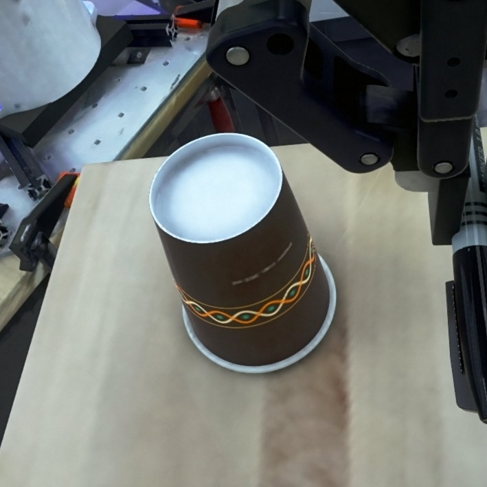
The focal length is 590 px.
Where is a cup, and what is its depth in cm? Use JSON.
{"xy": [216, 198], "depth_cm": 26.4}
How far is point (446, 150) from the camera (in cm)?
14.8
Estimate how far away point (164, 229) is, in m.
0.252
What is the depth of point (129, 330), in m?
0.358
